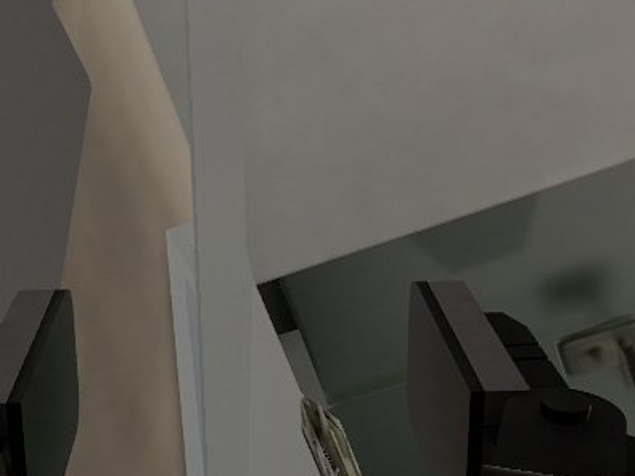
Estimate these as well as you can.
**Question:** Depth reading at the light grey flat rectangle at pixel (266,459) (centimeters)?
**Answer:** 44.3

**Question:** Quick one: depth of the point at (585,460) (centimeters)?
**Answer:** 10.6

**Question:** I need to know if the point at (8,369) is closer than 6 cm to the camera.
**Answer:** no

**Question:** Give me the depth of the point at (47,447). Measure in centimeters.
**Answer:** 13.3

